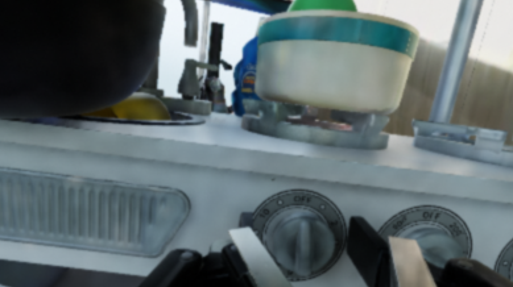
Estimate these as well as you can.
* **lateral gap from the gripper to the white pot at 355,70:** right 4.1 centimetres
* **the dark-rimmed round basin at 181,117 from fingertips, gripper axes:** left 10.1 centimetres, up 4.6 centimetres and forward 16.8 centimetres
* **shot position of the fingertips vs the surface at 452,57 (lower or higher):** lower
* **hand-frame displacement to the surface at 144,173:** left 8.8 centimetres, up 2.8 centimetres and forward 1.0 centimetres
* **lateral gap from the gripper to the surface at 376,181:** right 4.1 centimetres
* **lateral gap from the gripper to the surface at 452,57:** right 23.2 centimetres
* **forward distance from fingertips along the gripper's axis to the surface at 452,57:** 27.1 centimetres
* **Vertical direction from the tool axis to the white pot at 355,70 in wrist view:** up
